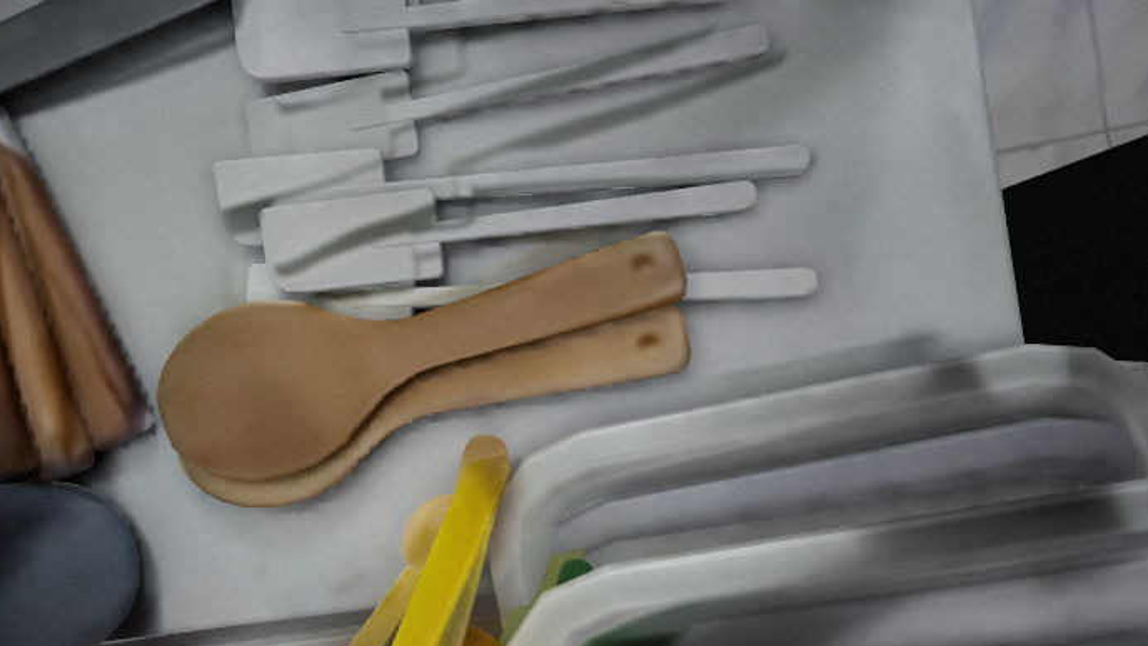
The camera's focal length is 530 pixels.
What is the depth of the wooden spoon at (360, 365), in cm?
22.4
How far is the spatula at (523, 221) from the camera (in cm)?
22.4
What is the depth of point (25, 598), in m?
0.192
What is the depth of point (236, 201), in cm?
23.3
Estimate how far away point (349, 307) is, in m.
0.230
